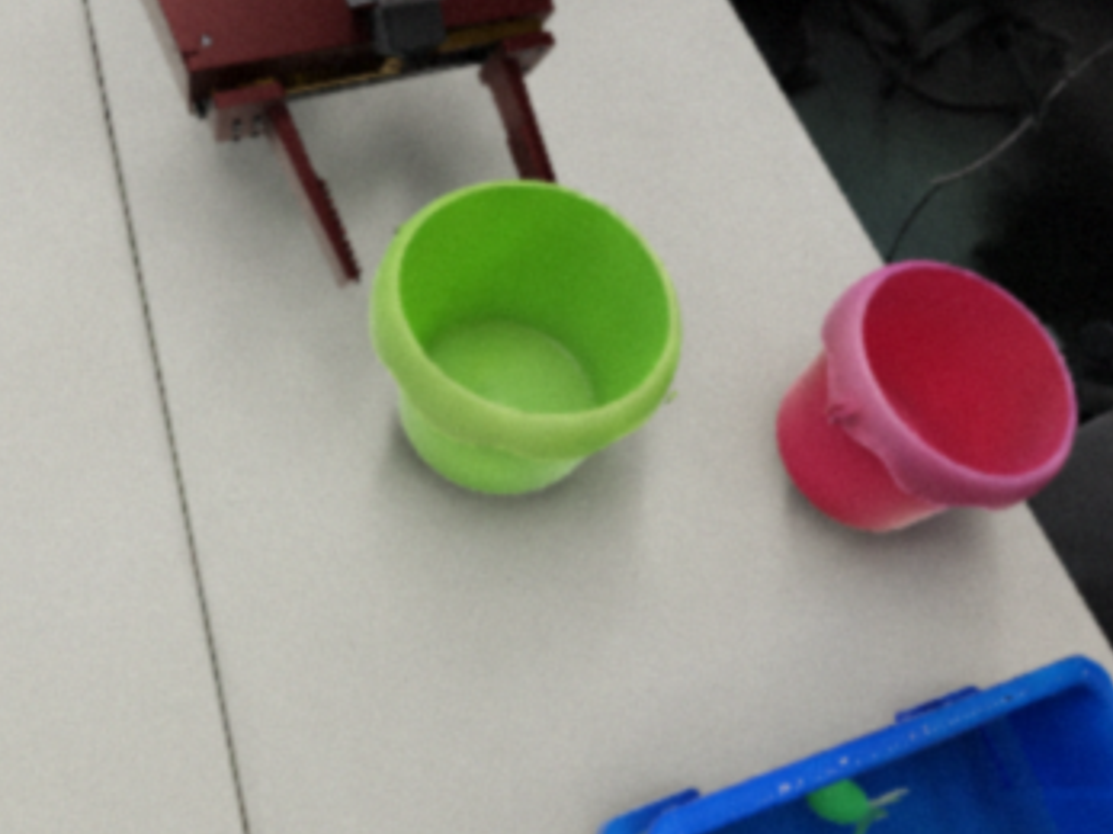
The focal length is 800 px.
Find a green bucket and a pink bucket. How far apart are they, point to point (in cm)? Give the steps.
Green bucket: pixel (476, 322), depth ≈ 39.6 cm
Pink bucket: pixel (918, 421), depth ≈ 44.2 cm
Difference in the image plane ≈ 24.3 cm
Depth difference = 44.2 - 39.6 = 4.6 cm
Distance = √(difference in the image plane² + depth difference²) = √(24.3² + 4.6²) = 24.7 cm
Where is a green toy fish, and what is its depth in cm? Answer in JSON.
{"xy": [841, 809], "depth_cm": 30.3}
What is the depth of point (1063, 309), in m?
1.627
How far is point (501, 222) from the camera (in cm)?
33.6
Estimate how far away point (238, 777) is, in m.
0.285
